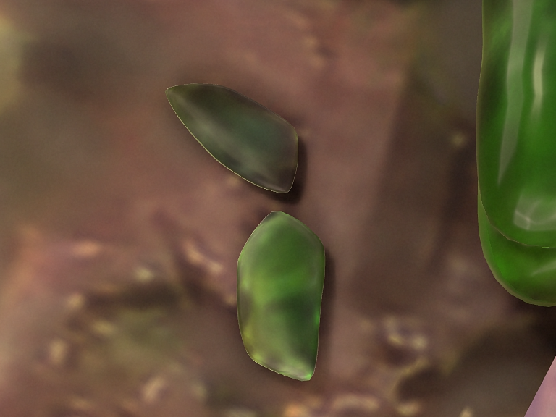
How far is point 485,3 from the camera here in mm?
485

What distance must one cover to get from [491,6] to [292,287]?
10.1 cm

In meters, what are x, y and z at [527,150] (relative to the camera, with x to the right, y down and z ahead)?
(0.065, -0.015, 0.457)

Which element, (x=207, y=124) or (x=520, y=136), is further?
(x=207, y=124)

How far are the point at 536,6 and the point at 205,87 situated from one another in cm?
12.1

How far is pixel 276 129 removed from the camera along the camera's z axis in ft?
1.762

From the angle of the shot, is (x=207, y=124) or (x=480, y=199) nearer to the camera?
(x=480, y=199)

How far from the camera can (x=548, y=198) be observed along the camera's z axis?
458mm

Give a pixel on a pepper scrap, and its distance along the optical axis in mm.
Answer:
(258, 139), 535 mm

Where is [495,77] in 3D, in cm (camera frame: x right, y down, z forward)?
(5.8, -3.5, 46.8)

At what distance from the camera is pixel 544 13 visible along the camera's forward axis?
1.517 feet

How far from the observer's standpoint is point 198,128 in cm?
53.8

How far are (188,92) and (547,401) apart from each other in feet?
1.091

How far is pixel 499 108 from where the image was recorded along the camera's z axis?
1.523ft

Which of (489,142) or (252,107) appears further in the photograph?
(252,107)

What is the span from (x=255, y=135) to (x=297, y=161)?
15 mm

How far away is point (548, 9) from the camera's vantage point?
0.462 metres

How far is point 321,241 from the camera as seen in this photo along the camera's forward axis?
52.5 cm
